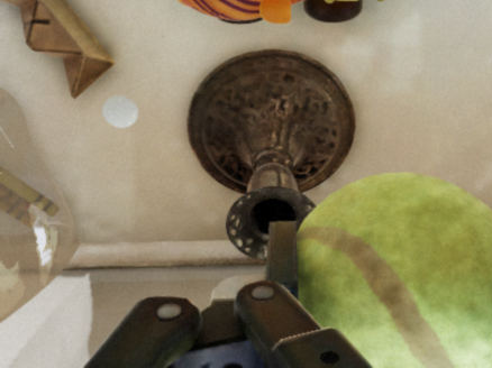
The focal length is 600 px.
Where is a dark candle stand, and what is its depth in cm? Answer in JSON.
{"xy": [291, 145], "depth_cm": 30.7}
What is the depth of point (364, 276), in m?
0.131
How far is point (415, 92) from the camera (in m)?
0.330
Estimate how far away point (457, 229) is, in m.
0.135
